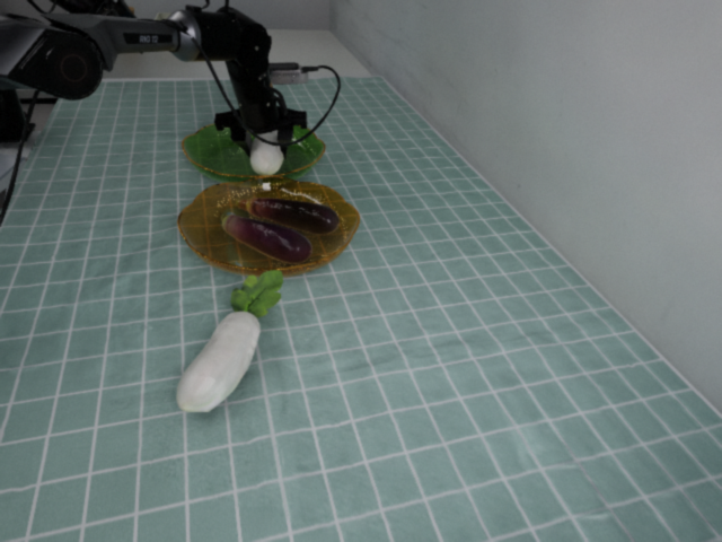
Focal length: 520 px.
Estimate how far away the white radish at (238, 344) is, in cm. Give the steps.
Real span ≈ 4.6 cm
Endpoints: (214, 330), (253, 354)
Span in the image = √((253 - 214)² + (354 - 330)²) = 46 px
Depth = focal length × real span / span in the image = 520 × 4.6 / 46 = 52.0 cm
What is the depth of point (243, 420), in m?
0.50
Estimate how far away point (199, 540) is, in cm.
40.8
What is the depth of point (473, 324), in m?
0.64
